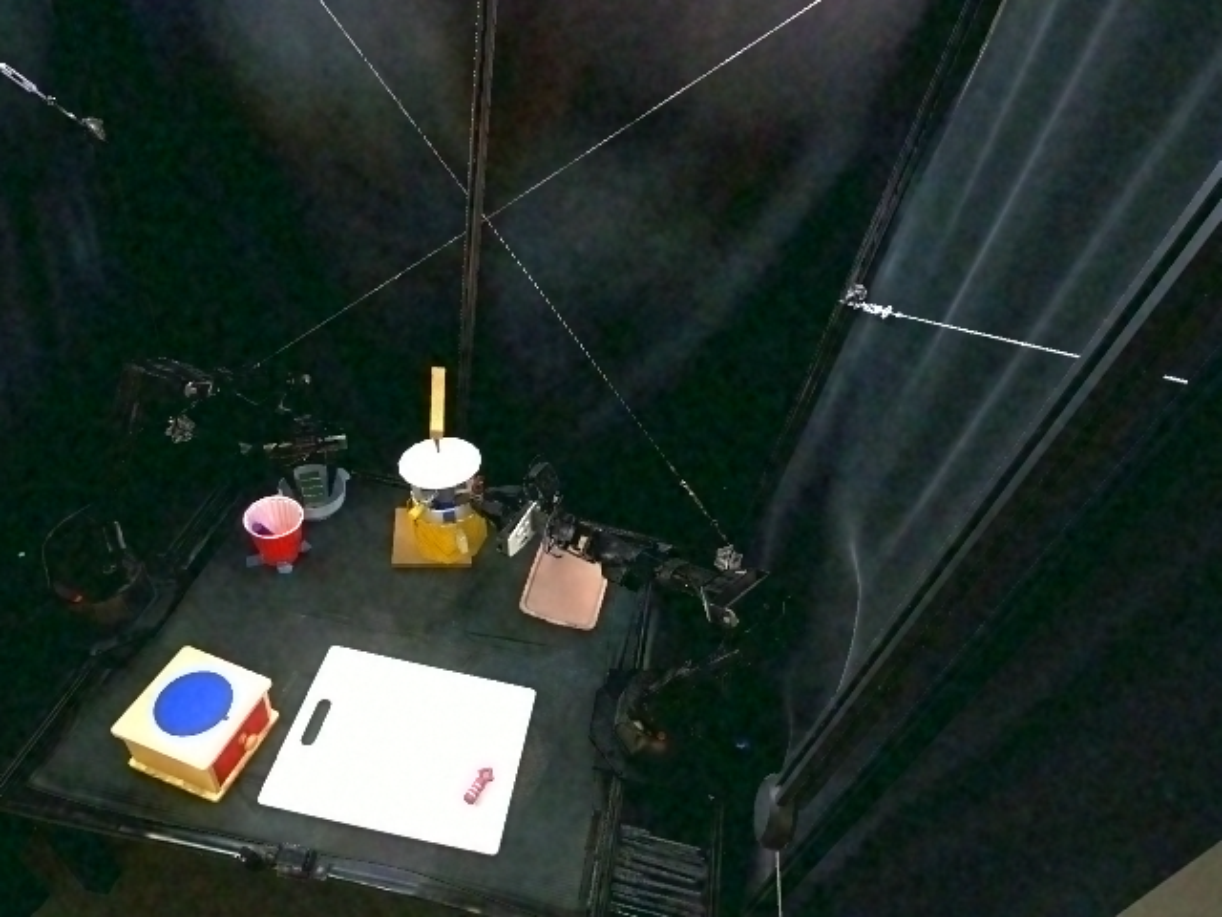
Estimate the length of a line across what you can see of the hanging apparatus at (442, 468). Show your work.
Physical span ≈ 12.6 cm
Edges: (399, 465), (475, 471)
Span in pixels = sqrt((475 - 399)^2 + (471 - 465)^2) = 76 px
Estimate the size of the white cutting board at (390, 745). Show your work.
Physical span ≈ 36.4 cm
Edges: (292, 724), (517, 773)
Span in pixels = sqrt((517 - 292)^2 + (773 - 724)^2) = 230 px
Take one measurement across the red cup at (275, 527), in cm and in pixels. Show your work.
Physical span ≈ 14.2 cm
Edges: (273, 497), (280, 572)
Span in pixels = sqrt((280 - 273)^2 + (572 - 497)^2) = 75 px
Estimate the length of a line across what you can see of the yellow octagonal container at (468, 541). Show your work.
Physical span ≈ 12.2 cm
Edges: (416, 542), (486, 535)
Span in pixels = sqrt((486 - 416)^2 + (542 - 535)^2) = 70 px
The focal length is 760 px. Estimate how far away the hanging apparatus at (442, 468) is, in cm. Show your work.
Distance = focal length * physical span / span in pixels = 760 * 12.6 / 76 = 126.0 cm
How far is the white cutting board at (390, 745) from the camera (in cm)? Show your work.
Distance = focal length * physical span / span in pixels = 760 * 36.4 / 230 = 120.3 cm
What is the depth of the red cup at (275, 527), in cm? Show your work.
Distance = focal length * physical span / span in pixels = 760 * 14.2 / 75 = 143.9 cm
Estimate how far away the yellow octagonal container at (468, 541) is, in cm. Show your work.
Distance = focal length * physical span / span in pixels = 760 * 12.2 / 70 = 132.5 cm
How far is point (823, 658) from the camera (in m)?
1.171
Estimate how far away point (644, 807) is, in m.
1.220
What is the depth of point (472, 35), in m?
1.044
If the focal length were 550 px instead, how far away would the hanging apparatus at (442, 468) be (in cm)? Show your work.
Distance = focal length * physical span / span in pixels = 550 * 12.6 / 76 = 91.2 cm
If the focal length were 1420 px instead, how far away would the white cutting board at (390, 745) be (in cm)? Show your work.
Distance = focal length * physical span / span in pixels = 1420 * 36.4 / 230 = 224.7 cm
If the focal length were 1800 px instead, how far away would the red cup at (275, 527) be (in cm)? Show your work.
Distance = focal length * physical span / span in pixels = 1800 * 14.2 / 75 = 340.8 cm
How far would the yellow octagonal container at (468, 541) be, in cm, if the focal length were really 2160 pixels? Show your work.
Distance = focal length * physical span / span in pixels = 2160 * 12.2 / 70 = 376.5 cm
